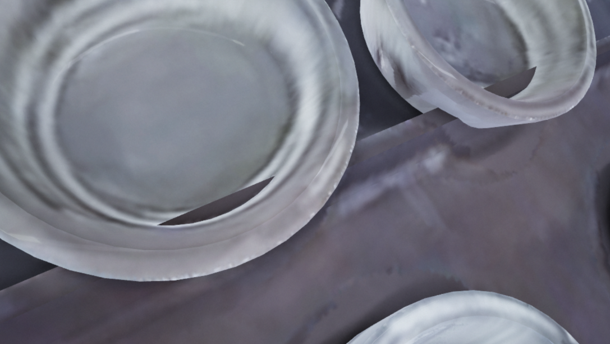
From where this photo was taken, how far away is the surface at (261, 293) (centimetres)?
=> 12.0cm
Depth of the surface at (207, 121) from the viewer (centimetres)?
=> 12.5cm
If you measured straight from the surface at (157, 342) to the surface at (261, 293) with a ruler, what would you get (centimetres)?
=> 3.1cm
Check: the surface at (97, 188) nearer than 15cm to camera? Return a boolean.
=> true
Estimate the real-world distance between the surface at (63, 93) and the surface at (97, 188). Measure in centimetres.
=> 3.0cm
